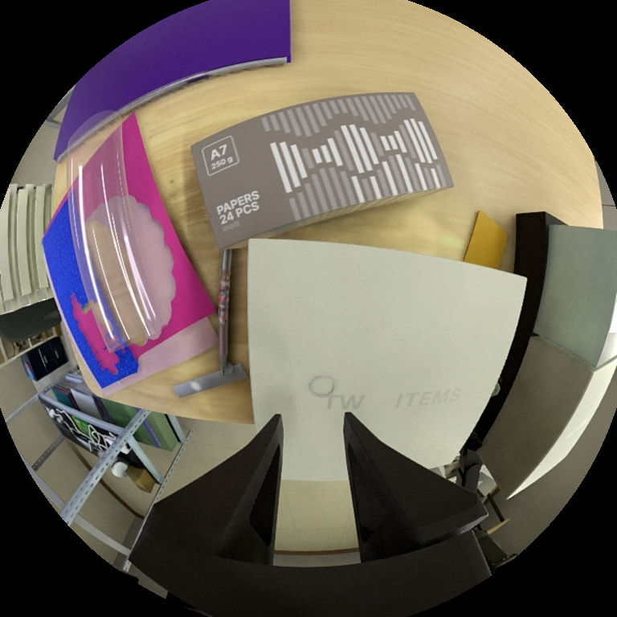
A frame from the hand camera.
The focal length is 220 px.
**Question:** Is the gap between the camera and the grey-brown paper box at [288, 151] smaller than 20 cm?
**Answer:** yes

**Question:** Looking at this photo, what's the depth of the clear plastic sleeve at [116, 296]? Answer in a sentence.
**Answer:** The clear plastic sleeve at [116, 296] is at a depth of 15.9 cm.

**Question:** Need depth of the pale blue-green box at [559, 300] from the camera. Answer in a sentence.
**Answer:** The camera sees the pale blue-green box at [559, 300] at a depth of 13.0 cm.

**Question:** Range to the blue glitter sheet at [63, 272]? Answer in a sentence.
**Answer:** The photo places the blue glitter sheet at [63, 272] at a depth of 19.9 cm.

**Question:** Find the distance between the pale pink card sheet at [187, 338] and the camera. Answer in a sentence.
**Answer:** The photo places the pale pink card sheet at [187, 338] at a depth of 22.8 cm.

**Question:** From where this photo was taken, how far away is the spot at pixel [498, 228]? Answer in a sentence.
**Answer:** The depth of the spot at pixel [498, 228] is 18.8 cm.

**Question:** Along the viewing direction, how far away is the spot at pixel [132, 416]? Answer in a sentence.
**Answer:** The camera sees the spot at pixel [132, 416] at a depth of 86.7 cm.

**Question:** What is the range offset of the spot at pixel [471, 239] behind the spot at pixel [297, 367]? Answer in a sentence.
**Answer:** The additional distance from the camera to the spot at pixel [471, 239], beyond the spot at pixel [297, 367], is 7.3 cm.

